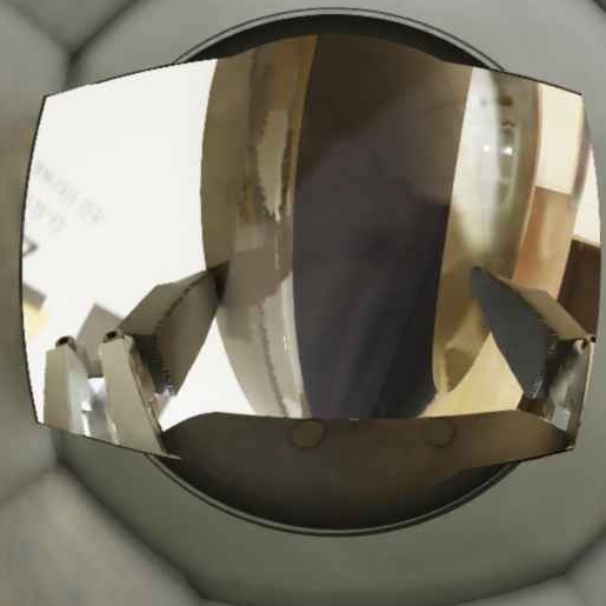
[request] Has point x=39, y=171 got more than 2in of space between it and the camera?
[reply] yes
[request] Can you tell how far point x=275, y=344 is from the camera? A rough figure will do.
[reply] 0.11m
